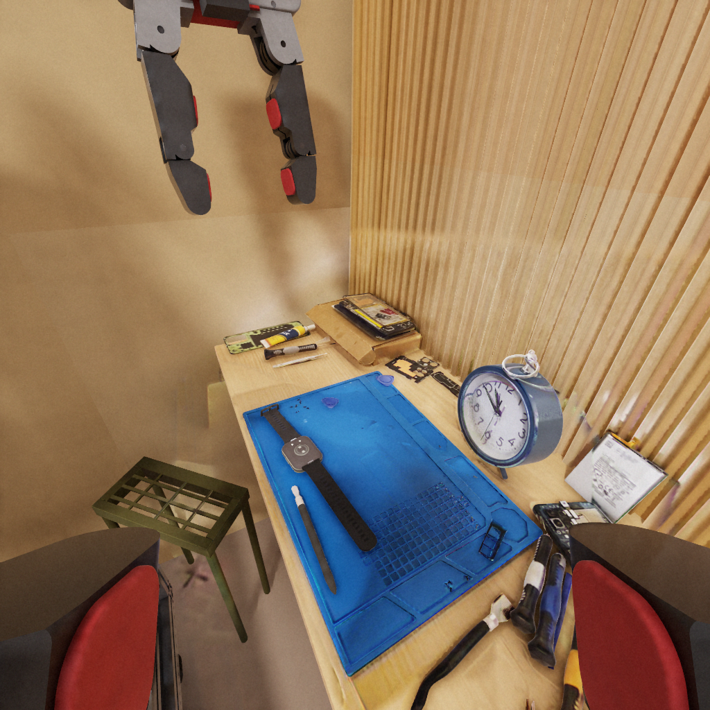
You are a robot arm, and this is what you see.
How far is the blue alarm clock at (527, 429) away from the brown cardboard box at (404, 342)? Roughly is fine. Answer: 11 inches
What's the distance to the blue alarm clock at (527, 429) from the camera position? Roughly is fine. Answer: 14 inches
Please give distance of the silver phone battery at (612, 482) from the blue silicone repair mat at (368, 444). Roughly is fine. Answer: 10 inches
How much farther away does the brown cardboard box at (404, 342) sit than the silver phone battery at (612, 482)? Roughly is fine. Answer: 10 inches
